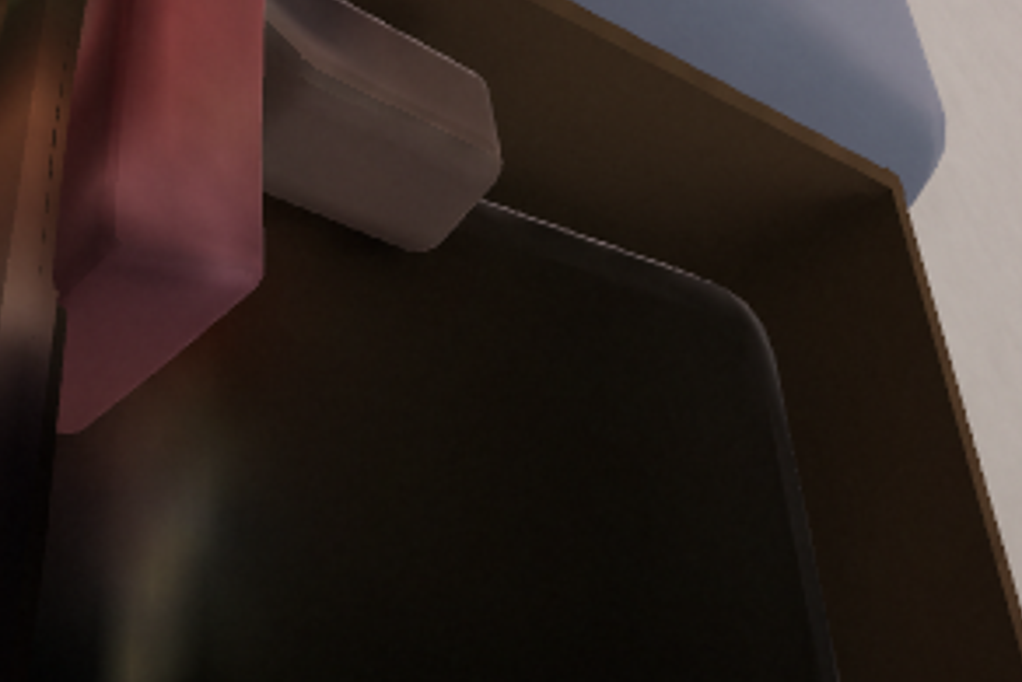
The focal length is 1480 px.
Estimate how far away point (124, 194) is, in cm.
13.4
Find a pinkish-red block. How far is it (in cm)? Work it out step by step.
Location: (162, 260)
Opposite edges: (70, 112), (261, 115)
Size in pixels = sqrt((261 - 70)**2 + (115 - 112)**2) = 191 px
Actual size ~ 1.8 cm
Distance from the camera = focal length * actual size / size in pixels = 1480 * 1.8 / 191 = 13.9 cm
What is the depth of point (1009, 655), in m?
0.25
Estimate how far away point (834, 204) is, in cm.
31.2
